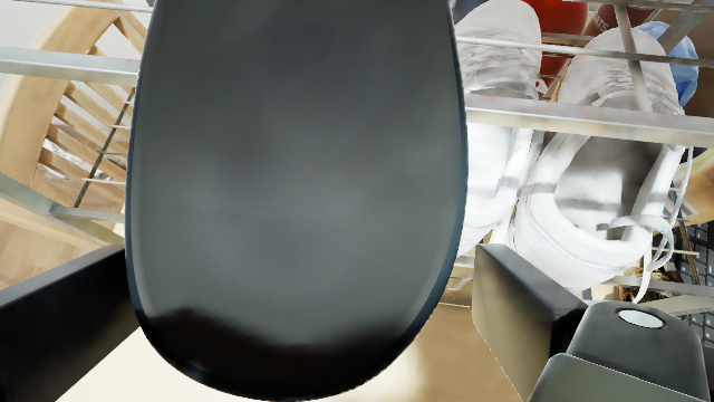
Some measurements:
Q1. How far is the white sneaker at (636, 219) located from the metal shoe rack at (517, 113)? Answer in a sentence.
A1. The Euclidean distance from the white sneaker at (636, 219) to the metal shoe rack at (517, 113) measures 0.170 meters.

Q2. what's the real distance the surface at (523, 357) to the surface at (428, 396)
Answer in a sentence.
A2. The vector from the surface at (523, 357) to the surface at (428, 396) has a length of 0.459 meters.

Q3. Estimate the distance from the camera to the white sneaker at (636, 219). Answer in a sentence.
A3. Seen from the camera, the white sneaker at (636, 219) lies at a depth of 0.230 meters.

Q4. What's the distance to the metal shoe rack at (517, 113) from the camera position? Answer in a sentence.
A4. The depth at the metal shoe rack at (517, 113) is 0.124 meters.

